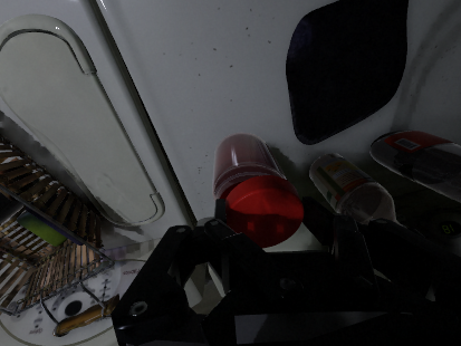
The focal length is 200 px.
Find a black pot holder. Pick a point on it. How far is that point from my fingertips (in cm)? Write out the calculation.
Where the fingertips would meet: at (262, 205), depth ≈ 17.0 cm
Black pot holder: at (325, 47), depth ≈ 27.4 cm
Forward = object depth - fingertip depth = 27.4 - 17.0 = 10.4 cm
Right of the fingertips ≈ 10.3 cm
Down from the fingertips ≈ -20.4 cm
Total distance = √(forward² + right² + down²) = √(10.4² + 10.3² + (-20.4)²) = 25.1 cm
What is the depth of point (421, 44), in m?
0.287
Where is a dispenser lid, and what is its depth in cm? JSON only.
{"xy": [38, 75], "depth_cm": 25.7}
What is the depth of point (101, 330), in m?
0.360
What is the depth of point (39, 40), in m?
0.241
